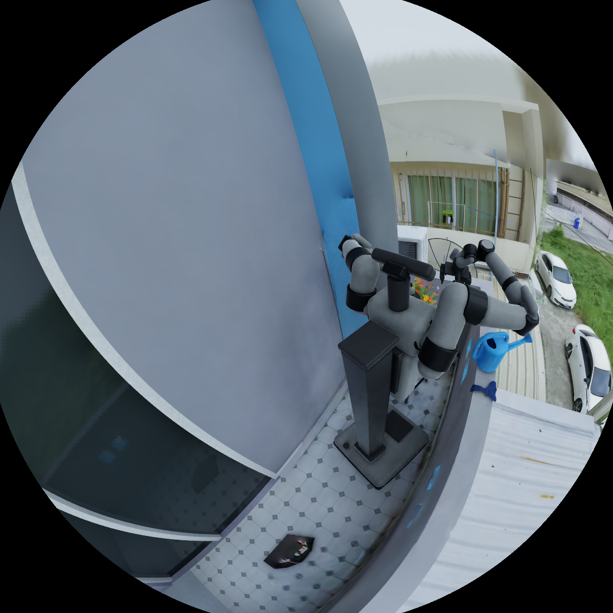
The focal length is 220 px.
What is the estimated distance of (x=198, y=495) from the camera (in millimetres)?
755

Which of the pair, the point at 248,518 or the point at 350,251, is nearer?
the point at 350,251

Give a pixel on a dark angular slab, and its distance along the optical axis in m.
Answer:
(293,548), 0.789 m

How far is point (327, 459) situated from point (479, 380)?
3.776 ft

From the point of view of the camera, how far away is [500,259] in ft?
1.674

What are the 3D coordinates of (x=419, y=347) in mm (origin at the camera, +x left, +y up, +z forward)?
(-302, -111, 533)

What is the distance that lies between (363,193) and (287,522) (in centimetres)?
198.9

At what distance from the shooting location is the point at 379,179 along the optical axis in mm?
1014

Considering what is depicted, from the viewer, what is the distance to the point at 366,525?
33.75 inches

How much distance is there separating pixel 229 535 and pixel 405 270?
75.61 inches

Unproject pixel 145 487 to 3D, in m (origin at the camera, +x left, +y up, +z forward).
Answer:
(0.681, -0.766, 0.527)

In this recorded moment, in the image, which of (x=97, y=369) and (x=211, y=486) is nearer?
(x=97, y=369)

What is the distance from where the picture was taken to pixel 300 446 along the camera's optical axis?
1.318 m

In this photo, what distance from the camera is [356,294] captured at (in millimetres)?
645

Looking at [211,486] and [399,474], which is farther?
[399,474]

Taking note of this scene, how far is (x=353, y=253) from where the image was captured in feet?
2.115

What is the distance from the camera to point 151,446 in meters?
0.572

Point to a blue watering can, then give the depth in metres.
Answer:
(488, 353), 0.671 metres

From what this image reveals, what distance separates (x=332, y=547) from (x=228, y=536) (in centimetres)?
73.2
